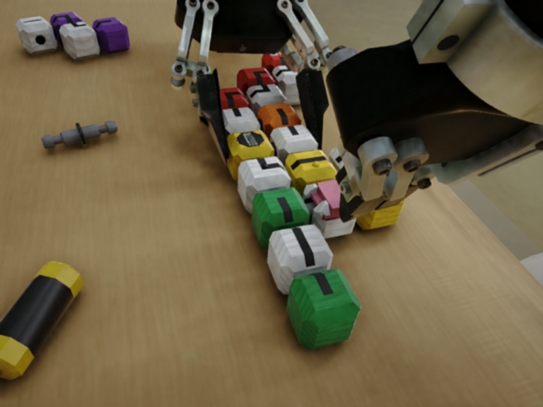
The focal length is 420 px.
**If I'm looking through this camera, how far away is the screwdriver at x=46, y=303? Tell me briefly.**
19.1 centimeters.

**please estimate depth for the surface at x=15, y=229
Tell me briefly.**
About 24.7 centimeters from the camera.

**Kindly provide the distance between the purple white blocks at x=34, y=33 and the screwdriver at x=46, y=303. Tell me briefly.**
approx 32.4 centimeters

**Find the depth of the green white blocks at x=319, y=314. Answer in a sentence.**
It's 18.4 centimeters away.

